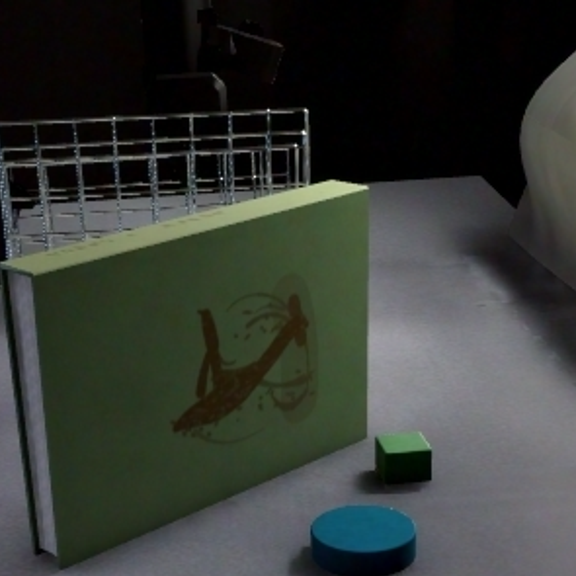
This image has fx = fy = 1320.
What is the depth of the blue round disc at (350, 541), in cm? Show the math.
True span ~ 5.2 cm
Edge pixels: (310, 541), (415, 541)
Span in pixels = 415 - 310 = 105 px
Depth = focal length * true span / span in pixels = 1320 * 5.2 / 105 = 65.4 cm
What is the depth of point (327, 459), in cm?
78.5
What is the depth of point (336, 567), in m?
0.65
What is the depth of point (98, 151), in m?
2.92
